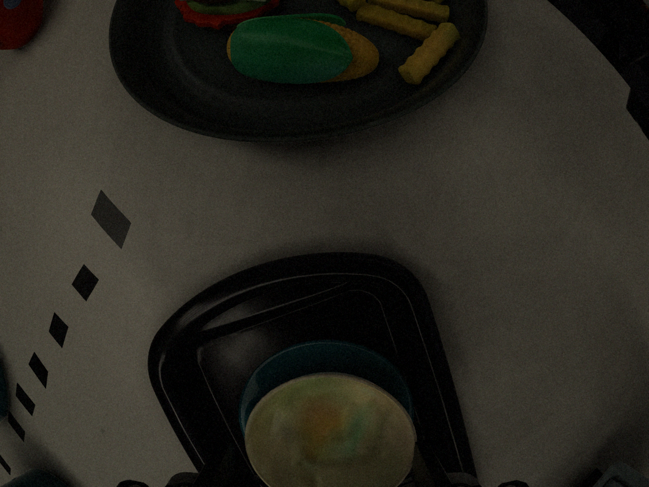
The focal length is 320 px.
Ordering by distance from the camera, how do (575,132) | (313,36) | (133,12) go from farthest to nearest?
1. (575,132)
2. (133,12)
3. (313,36)

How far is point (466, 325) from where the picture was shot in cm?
17.7

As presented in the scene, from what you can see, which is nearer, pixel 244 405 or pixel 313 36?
pixel 313 36

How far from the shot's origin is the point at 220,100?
175 millimetres

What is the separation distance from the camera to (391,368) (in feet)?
0.532

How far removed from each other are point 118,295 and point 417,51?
0.238m

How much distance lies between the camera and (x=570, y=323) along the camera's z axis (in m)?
0.177

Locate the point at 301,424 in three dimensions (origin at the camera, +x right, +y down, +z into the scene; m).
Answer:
(-0.013, 0.103, 0.164)

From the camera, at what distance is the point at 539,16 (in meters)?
0.185

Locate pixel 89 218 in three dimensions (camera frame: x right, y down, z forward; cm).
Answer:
(-15.9, -1.7, 18.0)

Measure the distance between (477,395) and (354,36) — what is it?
8.84 inches

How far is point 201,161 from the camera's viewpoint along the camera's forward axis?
18.1 centimetres

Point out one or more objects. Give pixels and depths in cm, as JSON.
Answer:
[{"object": "yellow toy fry", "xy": [441, 35], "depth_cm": 15.7}, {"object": "toy corn", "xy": [289, 49], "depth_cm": 14.0}]

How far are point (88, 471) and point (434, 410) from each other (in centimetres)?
27.8

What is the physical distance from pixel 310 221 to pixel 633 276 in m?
0.262

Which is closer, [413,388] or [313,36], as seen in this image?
[313,36]

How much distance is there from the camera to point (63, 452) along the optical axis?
173mm

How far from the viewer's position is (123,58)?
15.0 centimetres
